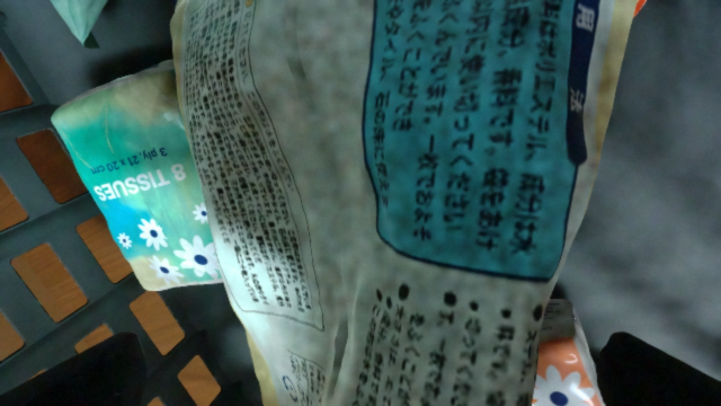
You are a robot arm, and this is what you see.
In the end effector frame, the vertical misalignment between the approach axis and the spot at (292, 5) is 69 millimetres up.
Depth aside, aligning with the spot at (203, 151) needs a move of 42 millimetres left and 35 millimetres up.
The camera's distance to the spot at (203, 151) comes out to 107 millimetres.
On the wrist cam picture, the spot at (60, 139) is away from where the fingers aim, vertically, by 20 millimetres up.
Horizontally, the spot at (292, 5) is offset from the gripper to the left.
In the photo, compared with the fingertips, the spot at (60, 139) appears higher.
